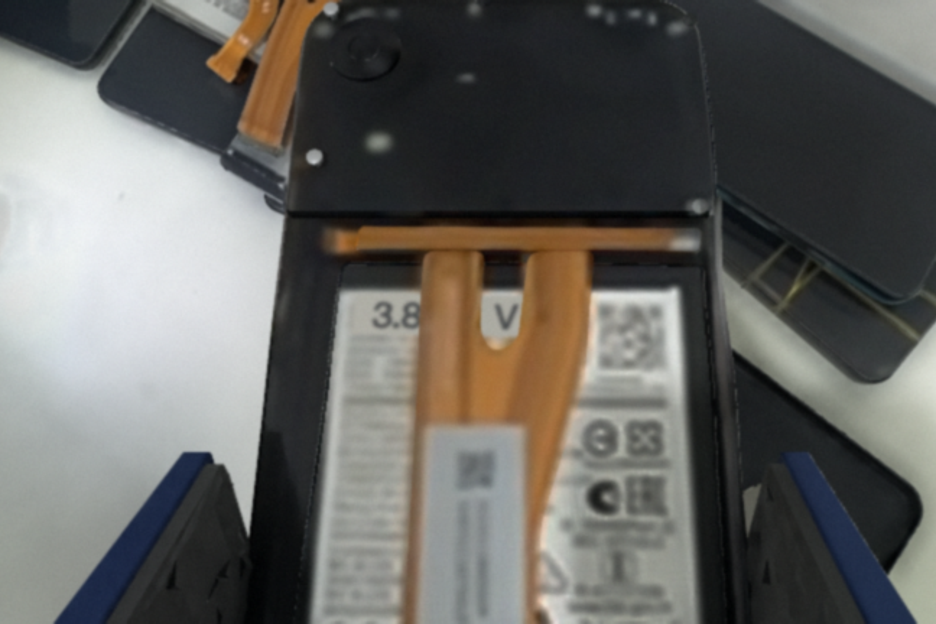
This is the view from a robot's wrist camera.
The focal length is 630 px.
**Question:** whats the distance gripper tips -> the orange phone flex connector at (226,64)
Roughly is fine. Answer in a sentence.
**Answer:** The Euclidean distance from the gripper fingertips to the orange phone flex connector at (226,64) is 22 cm.

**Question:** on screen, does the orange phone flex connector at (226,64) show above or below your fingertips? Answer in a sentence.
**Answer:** In the image, the orange phone flex connector at (226,64) is above the fingertips.

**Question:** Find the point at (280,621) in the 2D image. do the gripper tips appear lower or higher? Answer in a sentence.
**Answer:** In the 2D image, the gripper tips appear higher than the point at (280,621).

